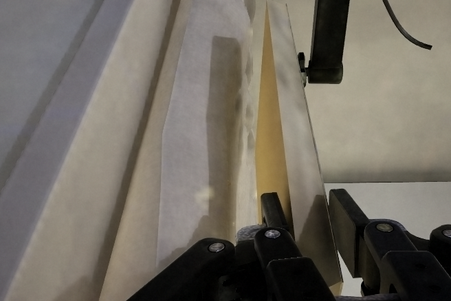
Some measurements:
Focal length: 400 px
Prompt: Looking at the image, how far left or right of the fingertips is the spot at pixel [192, 155]?
Response: Left: 5.2 cm

Prompt: Looking at the image, how far left or right of the fingertips is the spot at pixel [241, 52]?
Response: Left: 2.2 cm

Prompt: Up or down in the image to point at the spot at pixel [241, 52]?
Response: Up

Prompt: Along the gripper's pointing direction, would the spot at pixel [192, 155] lie beyond a 3.3 cm advance?
Response: Yes

Prompt: Quick one: depth of the spot at pixel [241, 52]?
Response: 32.6 cm

